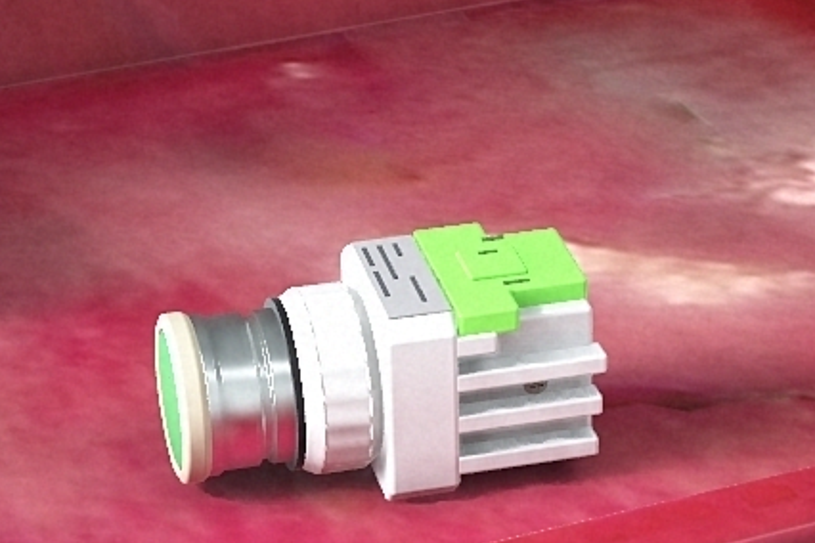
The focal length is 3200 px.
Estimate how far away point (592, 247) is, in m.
0.552
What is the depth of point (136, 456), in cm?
49.0
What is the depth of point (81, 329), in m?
0.526
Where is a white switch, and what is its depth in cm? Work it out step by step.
Location: (492, 316)
Endpoints: (160, 410), (592, 332)
Size in pixels = √((592 - 160)² + (410 - 332)²) = 439 px
Physical size ≈ 6.5 cm
Depth = focal length × physical size / size in pixels = 3200 × 6.5 / 439 = 47.4 cm
